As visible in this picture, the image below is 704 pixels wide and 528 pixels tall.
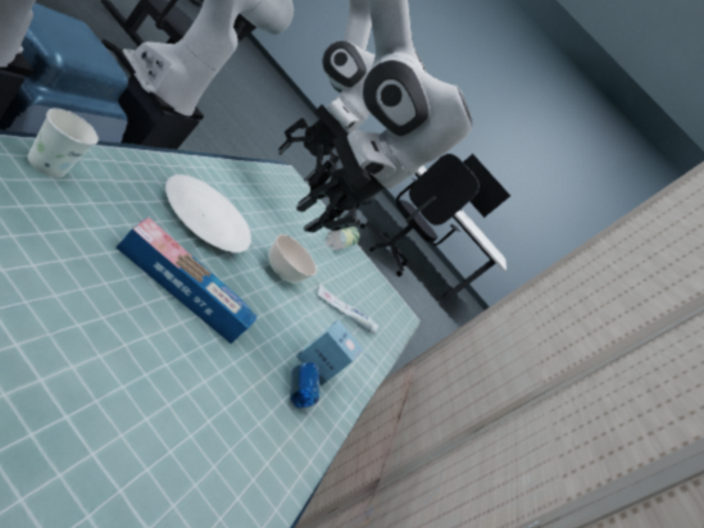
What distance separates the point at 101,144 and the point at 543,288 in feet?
4.25

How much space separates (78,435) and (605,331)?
1163 millimetres

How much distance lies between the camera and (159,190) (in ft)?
2.94

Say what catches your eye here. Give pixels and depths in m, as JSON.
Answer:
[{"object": "beige bowl", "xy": [295, 271], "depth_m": 0.988}, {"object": "white toothpaste tube", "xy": [366, 321], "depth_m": 1.162}, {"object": "dark blue snack packet", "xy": [304, 376], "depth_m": 0.798}, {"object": "white plate", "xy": [225, 223], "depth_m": 0.992}, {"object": "white paper cup", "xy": [55, 141], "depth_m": 0.655}, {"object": "small light blue box", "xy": [335, 338], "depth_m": 0.855}]

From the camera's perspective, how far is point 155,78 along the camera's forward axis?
1.15m

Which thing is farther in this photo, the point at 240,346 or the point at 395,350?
the point at 395,350

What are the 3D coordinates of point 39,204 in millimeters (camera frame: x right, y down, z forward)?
(-434, -83, 641)

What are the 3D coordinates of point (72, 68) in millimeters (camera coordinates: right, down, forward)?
(-556, -389, 917)

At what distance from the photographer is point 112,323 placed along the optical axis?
1.982 ft

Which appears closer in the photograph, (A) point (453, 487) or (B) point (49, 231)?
(B) point (49, 231)

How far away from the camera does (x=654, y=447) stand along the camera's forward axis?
74.1 cm

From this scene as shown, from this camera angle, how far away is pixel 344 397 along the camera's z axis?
35.78 inches

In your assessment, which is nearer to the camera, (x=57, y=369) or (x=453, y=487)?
(x=57, y=369)

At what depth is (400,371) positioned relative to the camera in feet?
5.81

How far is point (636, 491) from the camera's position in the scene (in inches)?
26.82

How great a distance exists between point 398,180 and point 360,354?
45.5 cm

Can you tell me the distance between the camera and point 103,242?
2.255 ft

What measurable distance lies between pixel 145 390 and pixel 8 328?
16.5 centimetres
